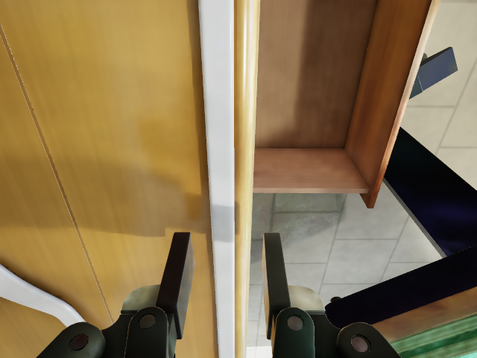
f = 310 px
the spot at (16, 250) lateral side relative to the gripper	left
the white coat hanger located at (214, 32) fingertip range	8.8 centimetres
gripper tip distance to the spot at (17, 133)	9.8 centimetres
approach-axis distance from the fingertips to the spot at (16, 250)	1.2 centimetres
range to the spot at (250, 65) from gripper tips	7.8 centimetres
